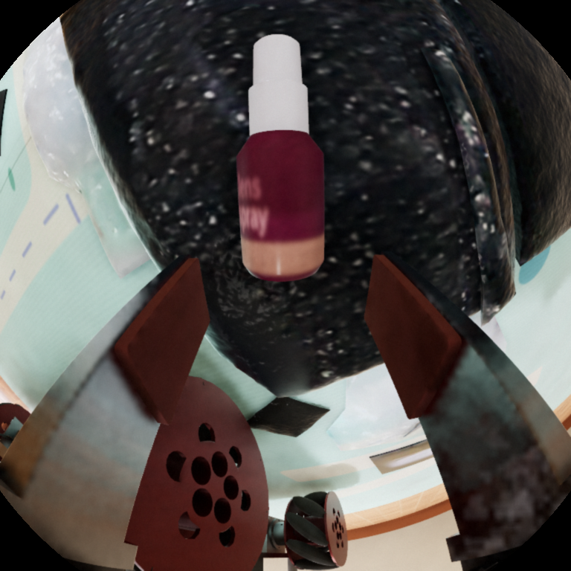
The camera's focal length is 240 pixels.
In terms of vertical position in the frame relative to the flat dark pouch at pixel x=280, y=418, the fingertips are further up.
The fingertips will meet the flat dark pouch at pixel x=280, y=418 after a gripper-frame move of 5 mm to the left, 201 mm down and 80 mm forward.
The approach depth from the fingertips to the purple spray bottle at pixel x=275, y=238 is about 5 mm.
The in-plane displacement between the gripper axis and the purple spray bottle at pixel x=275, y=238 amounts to 3 mm to the left and 15 mm up.
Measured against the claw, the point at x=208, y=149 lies left.
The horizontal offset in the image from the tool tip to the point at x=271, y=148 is 4 mm to the left.
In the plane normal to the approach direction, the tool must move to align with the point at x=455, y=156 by 82 mm to the right and 52 mm up.
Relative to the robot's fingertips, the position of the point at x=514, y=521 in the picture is lower.
